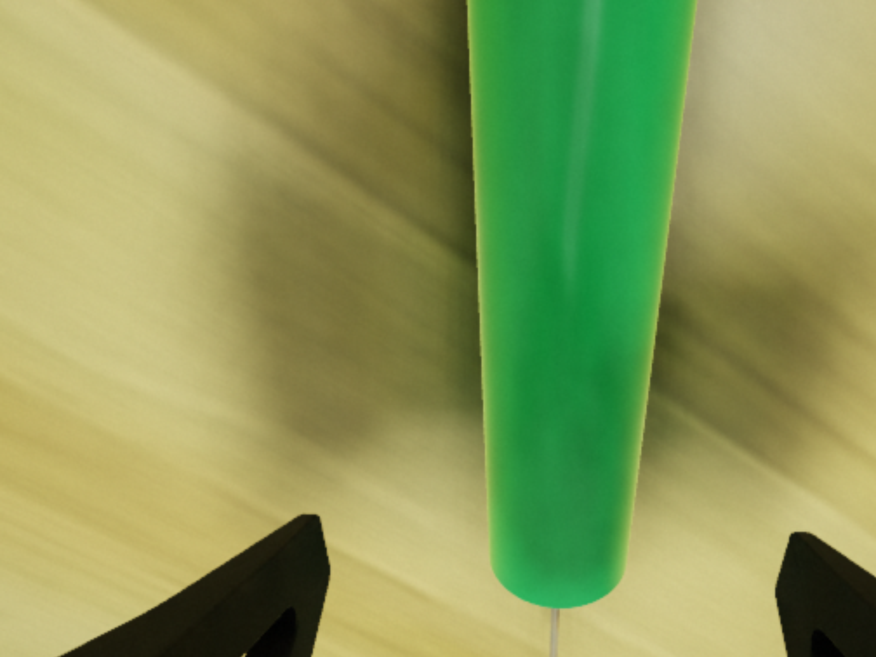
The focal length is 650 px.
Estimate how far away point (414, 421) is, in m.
0.141
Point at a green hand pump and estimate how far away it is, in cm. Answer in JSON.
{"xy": [541, 96], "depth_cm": 7.9}
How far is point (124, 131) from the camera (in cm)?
11.2
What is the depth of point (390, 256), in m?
0.122
